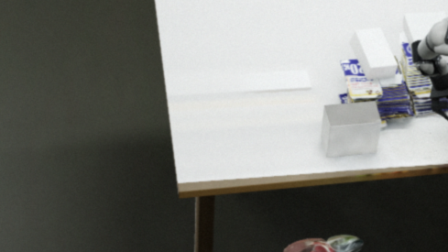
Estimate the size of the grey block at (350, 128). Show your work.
Actual size ≈ 15.6 cm
Edges: (348, 102), (353, 155)
Size in pixels = √((353 - 348)² + (155 - 102)²) = 53 px
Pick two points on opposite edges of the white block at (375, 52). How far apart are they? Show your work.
Actual size ≈ 10.1 cm
Edges: (358, 61), (389, 46)
Size in pixels = √((389 - 358)² + (61 - 46)²) = 34 px
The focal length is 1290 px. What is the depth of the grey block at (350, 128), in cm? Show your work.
Depth = focal length × actual size / size in pixels = 1290 × 15.6 / 53 = 379.7 cm
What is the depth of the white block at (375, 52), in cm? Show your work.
Depth = focal length × actual size / size in pixels = 1290 × 10.1 / 34 = 383.2 cm
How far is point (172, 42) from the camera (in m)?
3.983
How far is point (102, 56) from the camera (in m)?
5.021
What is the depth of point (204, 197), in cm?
386.0
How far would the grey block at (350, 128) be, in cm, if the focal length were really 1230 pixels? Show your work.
Depth = focal length × actual size / size in pixels = 1230 × 15.6 / 53 = 362.0 cm
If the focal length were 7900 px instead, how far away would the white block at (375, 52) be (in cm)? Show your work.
Depth = focal length × actual size / size in pixels = 7900 × 10.1 / 34 = 2346.8 cm
